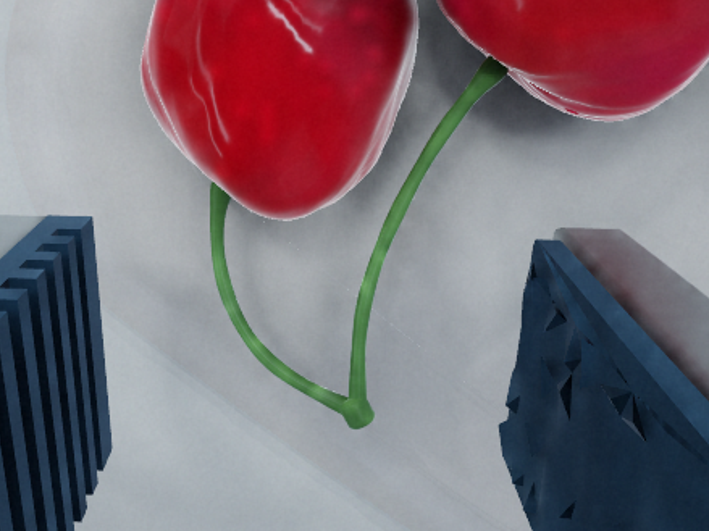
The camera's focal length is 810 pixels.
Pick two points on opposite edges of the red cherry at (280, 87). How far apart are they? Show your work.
Real size ≈ 2.9 cm
Opposite edges: (142, 87), (408, 87)
Size in the image = 408 - 142 = 266 px
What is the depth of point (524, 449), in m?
0.070
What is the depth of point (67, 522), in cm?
6.6
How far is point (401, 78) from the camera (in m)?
0.087
